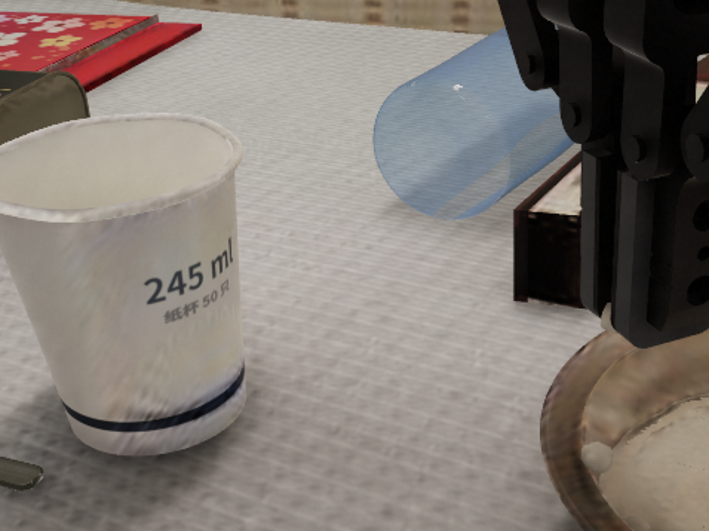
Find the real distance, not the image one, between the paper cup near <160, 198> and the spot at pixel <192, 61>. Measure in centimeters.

They're about 41 centimetres apart.

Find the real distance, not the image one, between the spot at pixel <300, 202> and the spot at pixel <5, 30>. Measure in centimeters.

They're about 35 centimetres apart.

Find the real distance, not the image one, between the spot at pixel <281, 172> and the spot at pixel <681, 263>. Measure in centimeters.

They're about 31 centimetres apart.

